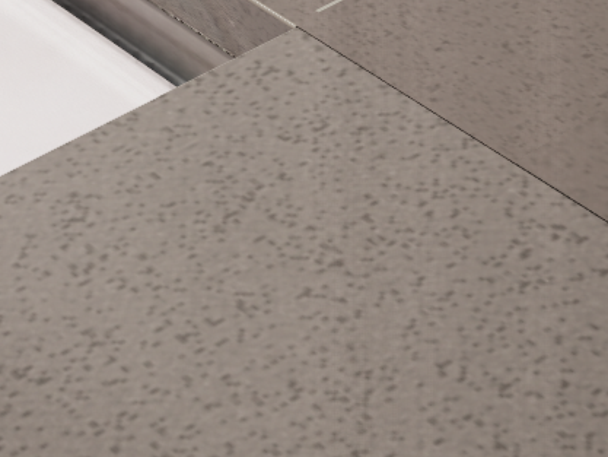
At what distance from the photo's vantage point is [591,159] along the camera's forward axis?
886mm

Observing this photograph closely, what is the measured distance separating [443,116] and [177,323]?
0.555 ft

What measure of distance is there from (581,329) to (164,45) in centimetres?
38.9

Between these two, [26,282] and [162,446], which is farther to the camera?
[26,282]

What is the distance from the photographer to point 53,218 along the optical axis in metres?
0.87

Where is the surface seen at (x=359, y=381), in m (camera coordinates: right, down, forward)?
(0.021, 0.057, 0.787)

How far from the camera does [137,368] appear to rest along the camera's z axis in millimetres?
797

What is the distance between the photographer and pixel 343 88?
0.93 metres

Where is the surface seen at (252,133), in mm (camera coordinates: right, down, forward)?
(-22, -41, 909)

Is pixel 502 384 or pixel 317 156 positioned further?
pixel 317 156

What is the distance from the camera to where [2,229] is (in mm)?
864

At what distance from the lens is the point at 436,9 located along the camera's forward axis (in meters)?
0.98

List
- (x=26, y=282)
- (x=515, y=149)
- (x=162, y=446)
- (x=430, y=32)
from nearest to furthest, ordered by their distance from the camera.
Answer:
(x=162, y=446) < (x=26, y=282) < (x=515, y=149) < (x=430, y=32)

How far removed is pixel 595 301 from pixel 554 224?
49 mm

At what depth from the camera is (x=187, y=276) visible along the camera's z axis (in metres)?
0.84

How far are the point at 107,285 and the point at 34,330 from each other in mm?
37

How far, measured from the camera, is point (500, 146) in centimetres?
89.5

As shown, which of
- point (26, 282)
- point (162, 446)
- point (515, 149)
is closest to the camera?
point (162, 446)

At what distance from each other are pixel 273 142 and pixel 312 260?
8.1 cm

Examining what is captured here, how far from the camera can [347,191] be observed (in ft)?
2.87

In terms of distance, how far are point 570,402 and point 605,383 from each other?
17 mm

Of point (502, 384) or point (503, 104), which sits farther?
point (503, 104)

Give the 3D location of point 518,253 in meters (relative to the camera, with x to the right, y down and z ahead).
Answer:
(0.085, 0.010, 0.841)
